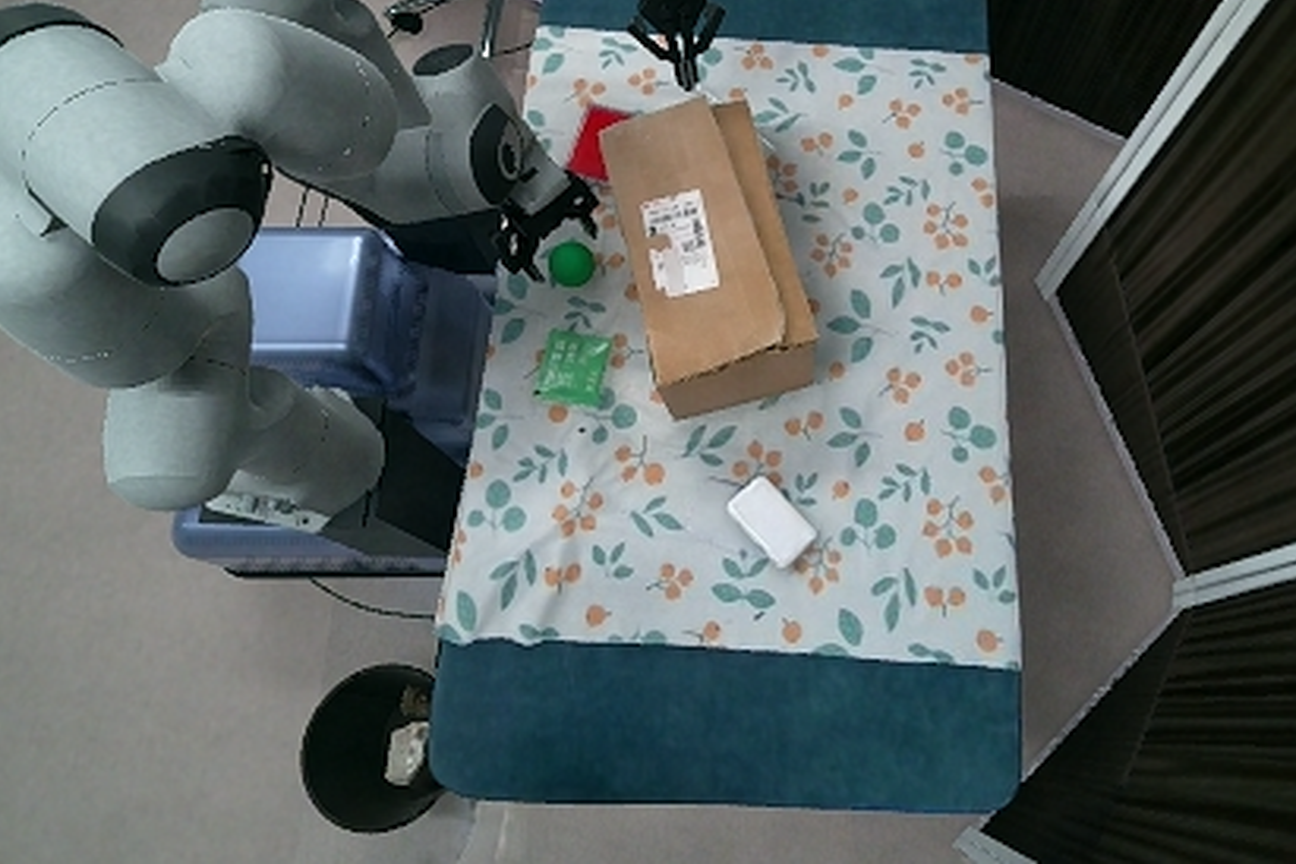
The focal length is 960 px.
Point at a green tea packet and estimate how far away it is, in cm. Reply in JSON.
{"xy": [575, 361], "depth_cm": 127.5}
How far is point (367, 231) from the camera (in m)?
1.346
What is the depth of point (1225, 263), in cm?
149.2
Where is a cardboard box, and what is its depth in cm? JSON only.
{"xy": [711, 241], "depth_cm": 115.4}
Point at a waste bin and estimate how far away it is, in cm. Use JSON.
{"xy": [379, 736], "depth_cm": 179.8}
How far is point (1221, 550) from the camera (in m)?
1.751
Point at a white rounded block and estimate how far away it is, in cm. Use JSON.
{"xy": [767, 518], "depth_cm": 119.9}
